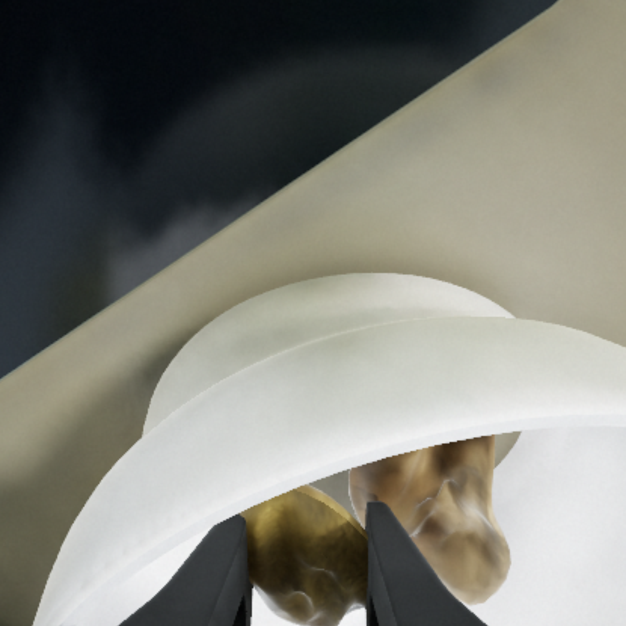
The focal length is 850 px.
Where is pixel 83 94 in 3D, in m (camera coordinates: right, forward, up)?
(-0.028, 0.103, 0.026)

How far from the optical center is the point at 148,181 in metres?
0.112

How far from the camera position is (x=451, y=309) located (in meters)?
0.125

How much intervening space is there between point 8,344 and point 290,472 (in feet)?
0.215

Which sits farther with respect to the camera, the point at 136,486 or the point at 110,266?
the point at 110,266

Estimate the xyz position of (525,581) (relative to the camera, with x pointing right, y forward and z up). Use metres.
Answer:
(0.042, 0.164, -0.053)

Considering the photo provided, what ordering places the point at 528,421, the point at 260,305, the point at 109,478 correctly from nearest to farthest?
the point at 528,421 < the point at 109,478 < the point at 260,305

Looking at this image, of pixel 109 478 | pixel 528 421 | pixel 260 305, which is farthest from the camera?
pixel 260 305

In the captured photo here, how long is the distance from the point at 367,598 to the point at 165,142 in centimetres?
7.5

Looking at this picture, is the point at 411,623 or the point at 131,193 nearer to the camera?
the point at 411,623

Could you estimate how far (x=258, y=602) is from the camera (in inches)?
6.43

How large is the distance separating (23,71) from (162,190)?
2.2cm

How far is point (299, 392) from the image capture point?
3.66 inches

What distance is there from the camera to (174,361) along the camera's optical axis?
140mm

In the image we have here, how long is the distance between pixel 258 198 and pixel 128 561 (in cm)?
5.1

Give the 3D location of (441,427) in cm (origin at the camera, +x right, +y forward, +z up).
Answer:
(1.3, 8.3, -1.1)

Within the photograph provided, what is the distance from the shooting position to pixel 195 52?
10.0cm

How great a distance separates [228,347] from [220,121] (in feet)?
0.117

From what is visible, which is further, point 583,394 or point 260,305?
point 260,305

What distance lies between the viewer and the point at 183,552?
0.153 meters

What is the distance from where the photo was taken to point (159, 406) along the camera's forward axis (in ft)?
0.444

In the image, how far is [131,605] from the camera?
0.467 ft
